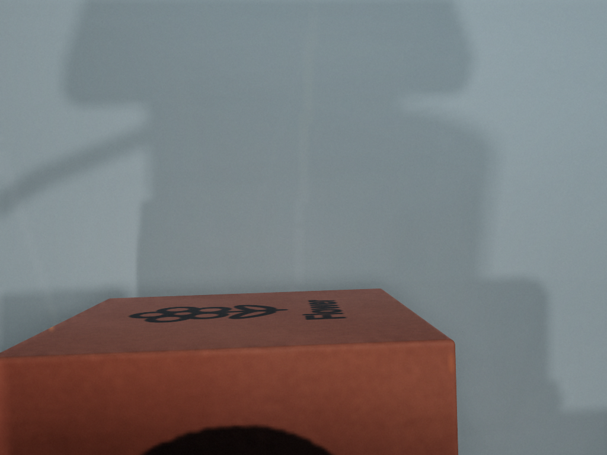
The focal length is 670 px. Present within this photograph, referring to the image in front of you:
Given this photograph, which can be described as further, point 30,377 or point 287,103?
point 287,103

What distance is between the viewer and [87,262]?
143 mm

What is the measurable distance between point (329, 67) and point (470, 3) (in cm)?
3.4

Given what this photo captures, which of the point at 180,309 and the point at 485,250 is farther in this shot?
the point at 485,250

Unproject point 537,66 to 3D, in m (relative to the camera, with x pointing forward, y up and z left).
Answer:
(0.145, 0.035, -0.051)

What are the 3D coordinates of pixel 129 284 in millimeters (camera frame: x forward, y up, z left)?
(143, -12, 37)

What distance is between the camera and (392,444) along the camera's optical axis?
7.2cm

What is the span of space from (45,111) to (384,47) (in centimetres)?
7.4

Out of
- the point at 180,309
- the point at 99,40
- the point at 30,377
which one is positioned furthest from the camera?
the point at 99,40

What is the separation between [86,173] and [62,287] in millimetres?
25

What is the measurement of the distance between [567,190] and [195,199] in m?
0.081

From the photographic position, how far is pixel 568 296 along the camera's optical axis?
0.147 m

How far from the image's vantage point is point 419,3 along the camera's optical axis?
14.4cm

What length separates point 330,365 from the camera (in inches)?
2.82

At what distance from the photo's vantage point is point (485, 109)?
14.5 cm

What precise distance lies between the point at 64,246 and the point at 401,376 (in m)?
0.094

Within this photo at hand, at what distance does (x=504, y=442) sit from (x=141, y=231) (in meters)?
0.091

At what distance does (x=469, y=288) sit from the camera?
146mm

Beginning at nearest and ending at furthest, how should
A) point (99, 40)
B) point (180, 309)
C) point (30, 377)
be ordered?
point (30, 377), point (180, 309), point (99, 40)

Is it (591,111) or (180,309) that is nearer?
(180,309)

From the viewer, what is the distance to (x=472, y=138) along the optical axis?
14.5cm

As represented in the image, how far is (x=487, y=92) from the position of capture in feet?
0.476

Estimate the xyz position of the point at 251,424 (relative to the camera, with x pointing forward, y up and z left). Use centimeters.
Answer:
(7.1, -2.1, 0.6)
